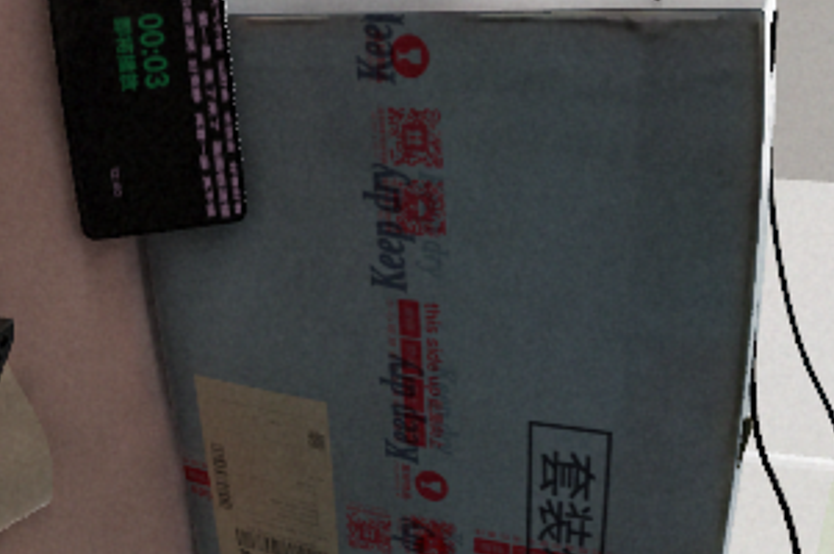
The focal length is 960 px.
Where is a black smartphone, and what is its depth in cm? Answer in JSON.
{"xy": [164, 123], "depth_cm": 38.6}
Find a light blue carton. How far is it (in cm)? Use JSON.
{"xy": [383, 361], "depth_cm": 39.3}
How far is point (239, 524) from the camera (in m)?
0.459
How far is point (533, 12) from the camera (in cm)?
32.7
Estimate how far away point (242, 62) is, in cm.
38.4
